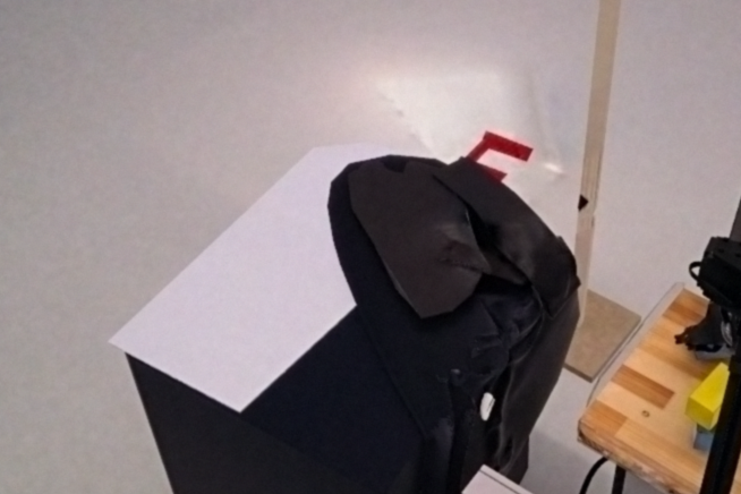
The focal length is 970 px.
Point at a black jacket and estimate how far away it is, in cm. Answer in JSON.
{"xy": [433, 289], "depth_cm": 118.3}
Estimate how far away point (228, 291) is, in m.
1.273
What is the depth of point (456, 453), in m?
1.101
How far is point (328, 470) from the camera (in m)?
1.071
